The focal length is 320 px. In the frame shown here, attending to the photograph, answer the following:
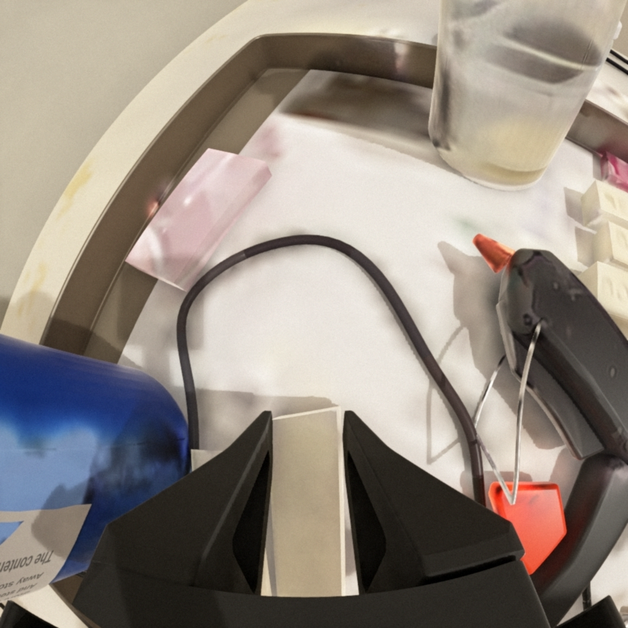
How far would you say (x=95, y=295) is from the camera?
16.1cm

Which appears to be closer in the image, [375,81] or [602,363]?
[602,363]

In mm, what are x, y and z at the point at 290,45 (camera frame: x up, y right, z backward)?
(204, -18, -179)

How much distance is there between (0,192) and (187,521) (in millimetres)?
324

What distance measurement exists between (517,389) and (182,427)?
0.145 meters

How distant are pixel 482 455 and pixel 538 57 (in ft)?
0.500

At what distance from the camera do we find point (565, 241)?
0.402 ft

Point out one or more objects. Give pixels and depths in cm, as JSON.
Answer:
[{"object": "pink rectangular block", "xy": [175, 237], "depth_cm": 14.9}, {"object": "cream rectangular bar", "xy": [300, 549], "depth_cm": 9.5}, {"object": "black glue gun", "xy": [561, 313], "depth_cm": 9.0}]

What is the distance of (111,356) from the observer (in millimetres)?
155

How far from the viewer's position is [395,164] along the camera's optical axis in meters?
0.151

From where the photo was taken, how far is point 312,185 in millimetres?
156

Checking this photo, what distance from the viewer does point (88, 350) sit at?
0.526 ft

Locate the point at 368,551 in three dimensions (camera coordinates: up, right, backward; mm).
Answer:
(-71, 16, -75)

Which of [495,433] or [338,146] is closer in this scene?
[495,433]

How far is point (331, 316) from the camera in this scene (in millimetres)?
135

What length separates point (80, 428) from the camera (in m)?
0.071

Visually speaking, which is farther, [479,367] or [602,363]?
[479,367]

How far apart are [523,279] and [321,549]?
0.404 feet
